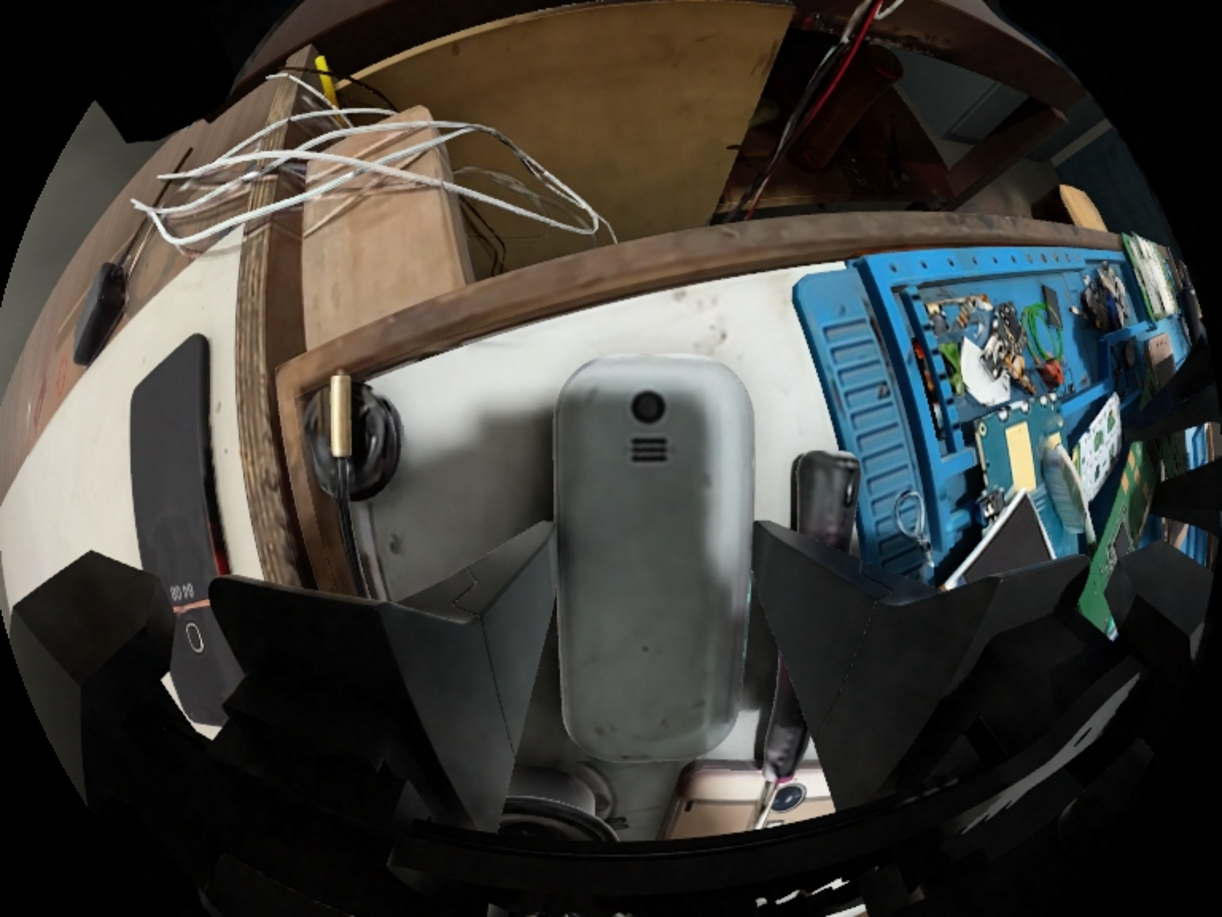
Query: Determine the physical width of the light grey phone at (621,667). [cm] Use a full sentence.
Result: The estimated width of the light grey phone at (621,667) is 4.9 centimeters.
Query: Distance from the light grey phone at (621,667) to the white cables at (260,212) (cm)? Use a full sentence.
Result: The segment joining the white cables at (260,212) and the light grey phone at (621,667) has a length of 20.2 centimeters.
